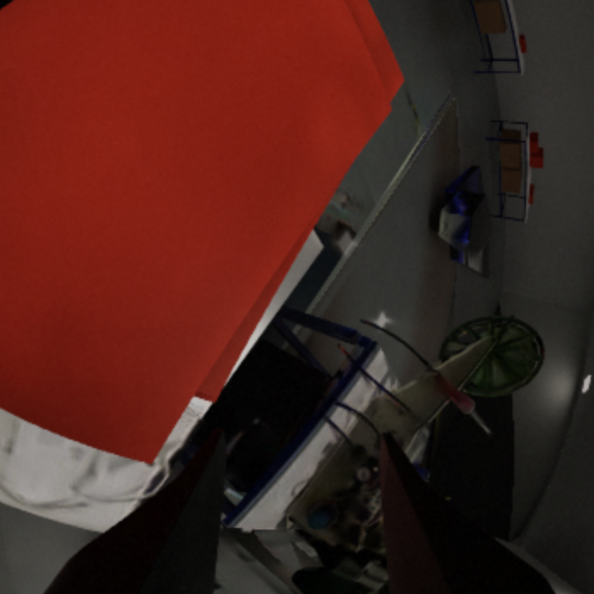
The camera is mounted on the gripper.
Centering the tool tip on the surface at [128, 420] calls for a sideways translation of 102 mm left.
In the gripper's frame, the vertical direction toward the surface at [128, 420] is down.
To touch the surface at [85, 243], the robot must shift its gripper 99 mm left, 80 mm up and 26 mm forward.
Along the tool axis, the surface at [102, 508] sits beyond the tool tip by 144 mm.
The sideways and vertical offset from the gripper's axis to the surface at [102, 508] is 288 mm left and 277 mm down.
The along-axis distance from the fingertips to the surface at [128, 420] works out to 42 mm.
